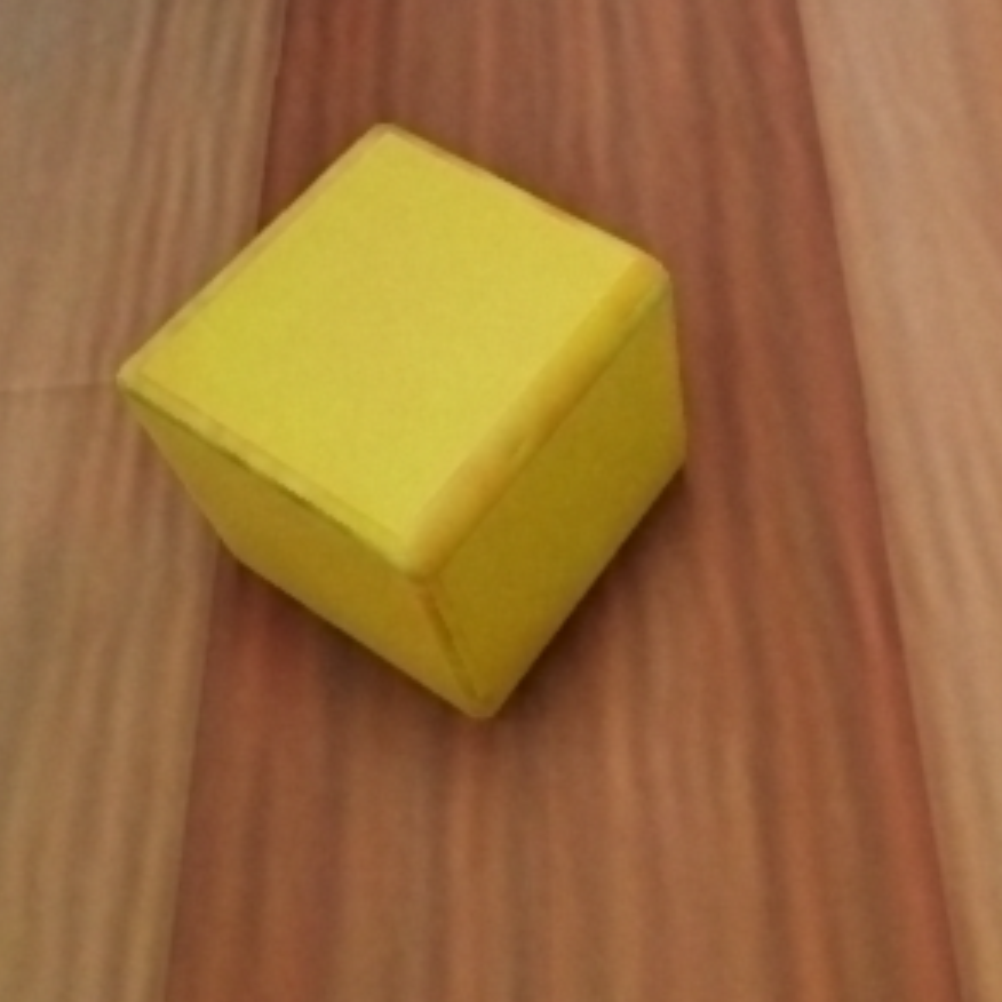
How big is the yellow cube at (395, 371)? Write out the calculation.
Actual size ≈ 3.8 cm
Edges: (238, 254), (624, 542)
Size in pixels = √((624 − 238)² + (542 − 254)²) = 482 px
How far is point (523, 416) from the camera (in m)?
0.098
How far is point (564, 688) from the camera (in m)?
0.118
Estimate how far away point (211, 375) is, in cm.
10.0
